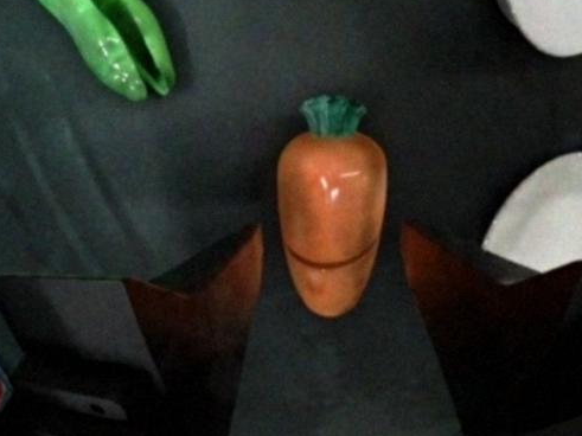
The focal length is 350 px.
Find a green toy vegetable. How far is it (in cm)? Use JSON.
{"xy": [94, 24], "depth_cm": 8.2}
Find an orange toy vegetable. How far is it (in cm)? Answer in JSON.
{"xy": [350, 216], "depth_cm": 9.8}
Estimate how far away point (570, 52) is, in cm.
7.7
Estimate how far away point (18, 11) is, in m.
0.087
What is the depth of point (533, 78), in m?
0.111
